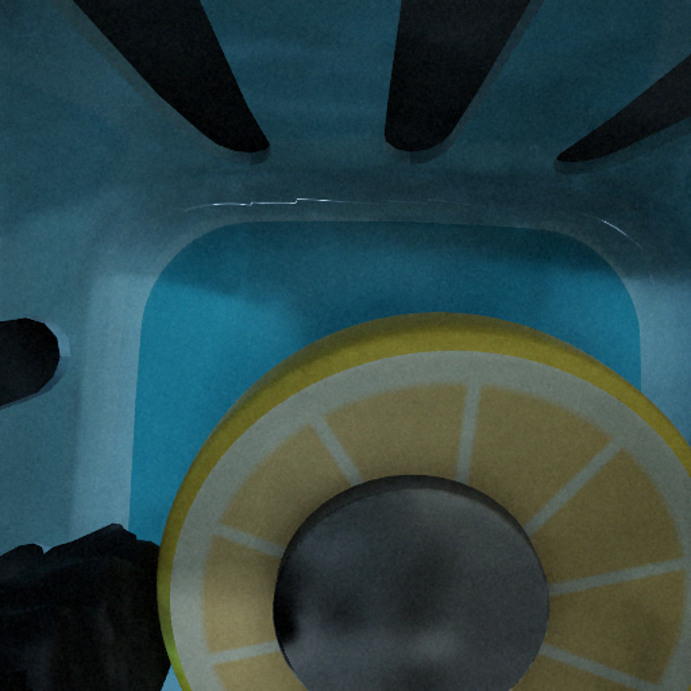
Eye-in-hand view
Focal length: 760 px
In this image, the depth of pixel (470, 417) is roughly 6.3cm.
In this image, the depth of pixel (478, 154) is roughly 11.1cm.
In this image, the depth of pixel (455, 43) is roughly 12.5cm.
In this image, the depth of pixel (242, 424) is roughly 6.3cm.
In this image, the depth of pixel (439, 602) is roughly 6.4cm.
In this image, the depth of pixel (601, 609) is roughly 6.8cm.
